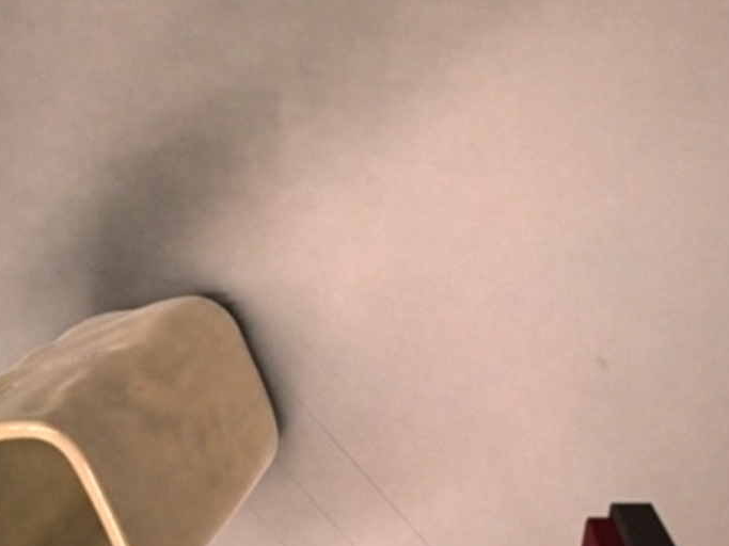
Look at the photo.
Give the depth of the beige square cup at (12, 474) relative to the camera. Report lengths in centimeters.
About 33 centimetres.
Depth to the point at (679, 518), please. Report lengths in centimeters.
About 33 centimetres.
Which is the more faraway one, the point at (525, 506) or the point at (656, 544)?
The point at (525, 506).
